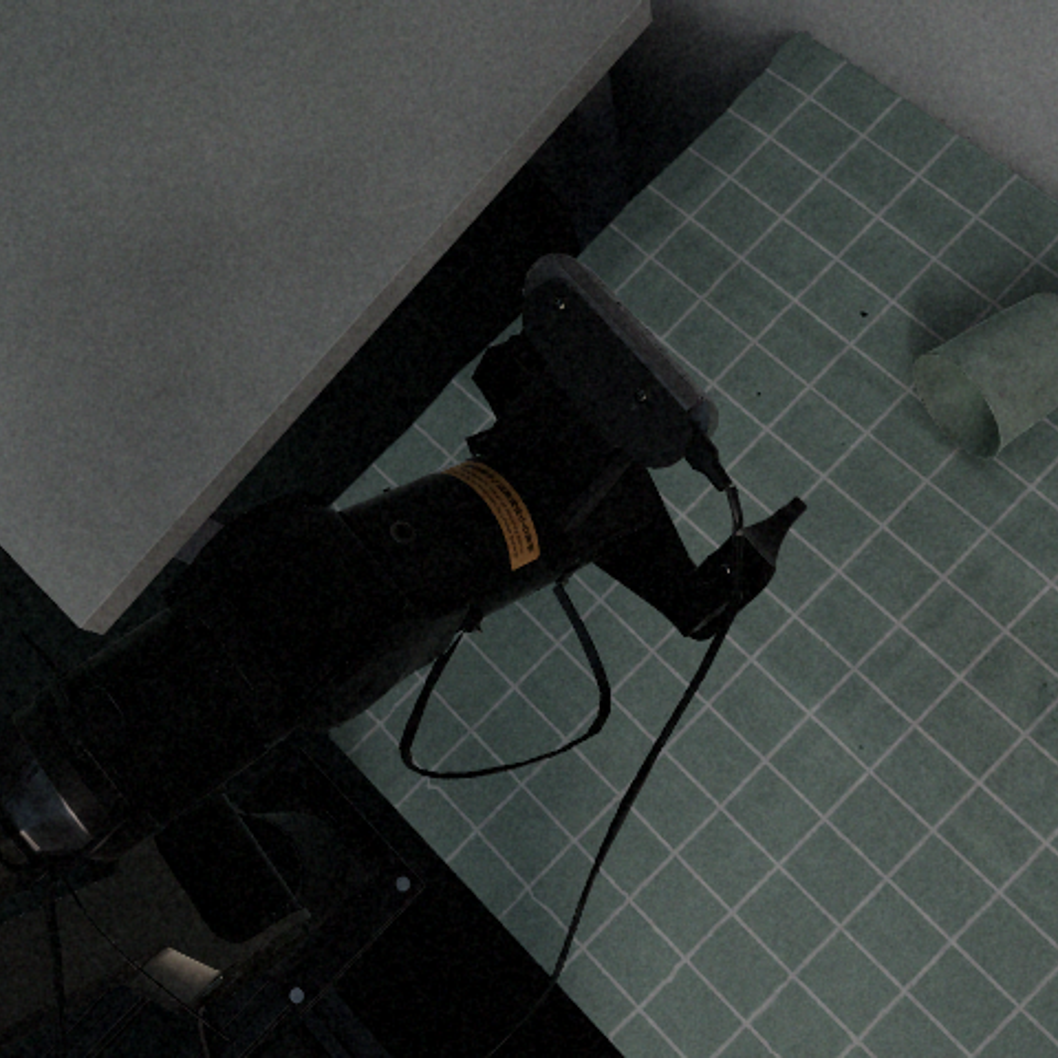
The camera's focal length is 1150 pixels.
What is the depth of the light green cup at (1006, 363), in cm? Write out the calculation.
Real span ~ 6.6 cm
Edge pixels: (976, 325), (1046, 414)
Apparent span = sqrt((1046 - 976)**2 + (414 - 325)**2) = 113 px
Distance from the camera = focal length * real span / apparent span = 1150 * 6.6 / 113 = 67.2 cm
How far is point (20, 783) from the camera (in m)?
0.335
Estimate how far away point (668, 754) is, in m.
0.713
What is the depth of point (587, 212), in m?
1.160
